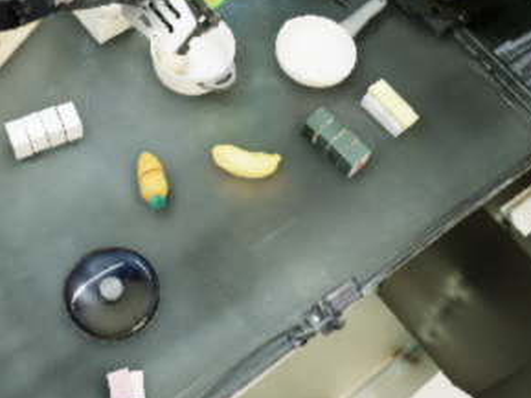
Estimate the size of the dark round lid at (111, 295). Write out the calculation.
Real span ≈ 11.6 cm
Edges: (62, 295), (159, 295)
Apparent span = 159 − 62 = 97 px
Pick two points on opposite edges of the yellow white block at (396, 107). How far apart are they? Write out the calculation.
Real span ≈ 7.6 cm
Edges: (372, 84), (411, 122)
Apparent span = √((411 − 372)² + (122 − 84)²) = 54 px
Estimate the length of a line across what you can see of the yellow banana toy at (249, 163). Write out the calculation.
Real span ≈ 8.3 cm
Edges: (213, 156), (275, 168)
Apparent span = √((275 − 213)² + (168 − 156)²) = 63 px
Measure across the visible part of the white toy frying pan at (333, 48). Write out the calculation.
Real span ≈ 9.5 cm
Edges: (328, 18), (344, 78)
Apparent span = √((344 − 328)² + (78 − 18)²) = 62 px
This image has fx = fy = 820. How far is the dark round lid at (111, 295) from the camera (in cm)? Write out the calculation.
Depth = focal length × real span / apparent span = 820 × 11.6 / 97 = 98.1 cm
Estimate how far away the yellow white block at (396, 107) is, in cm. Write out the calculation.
Depth = focal length × real span / apparent span = 820 × 7.6 / 54 = 115.4 cm
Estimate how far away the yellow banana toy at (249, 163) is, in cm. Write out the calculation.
Depth = focal length × real span / apparent span = 820 × 8.3 / 63 = 108.0 cm
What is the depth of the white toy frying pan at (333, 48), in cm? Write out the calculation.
Depth = focal length × real span / apparent span = 820 × 9.5 / 62 = 125.6 cm
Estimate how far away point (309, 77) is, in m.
1.180
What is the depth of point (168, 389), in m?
0.955
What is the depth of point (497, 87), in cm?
120.9
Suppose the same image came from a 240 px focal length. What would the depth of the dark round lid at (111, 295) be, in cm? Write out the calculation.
Depth = focal length × real span / apparent span = 240 × 11.6 / 97 = 28.7 cm
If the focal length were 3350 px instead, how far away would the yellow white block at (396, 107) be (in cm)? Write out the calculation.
Depth = focal length × real span / apparent span = 3350 × 7.6 / 54 = 471.5 cm
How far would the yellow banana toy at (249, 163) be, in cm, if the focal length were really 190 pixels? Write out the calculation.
Depth = focal length × real span / apparent span = 190 × 8.3 / 63 = 25.0 cm
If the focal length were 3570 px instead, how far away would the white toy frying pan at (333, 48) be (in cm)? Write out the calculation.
Depth = focal length × real span / apparent span = 3570 × 9.5 / 62 = 547.0 cm
